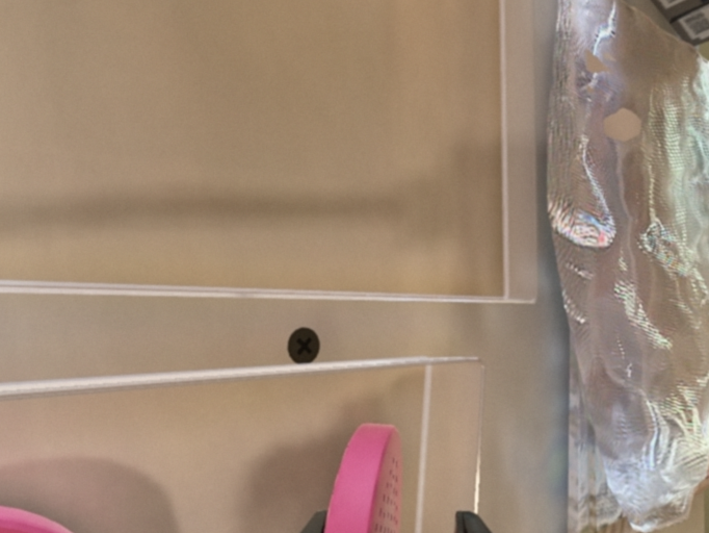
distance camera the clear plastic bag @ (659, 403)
0.169 meters
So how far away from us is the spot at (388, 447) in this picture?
0.086 meters
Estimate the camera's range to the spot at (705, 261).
0.212 meters
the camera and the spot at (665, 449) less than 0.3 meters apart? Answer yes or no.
yes
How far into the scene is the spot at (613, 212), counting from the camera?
0.175 meters
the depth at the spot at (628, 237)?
0.182 meters
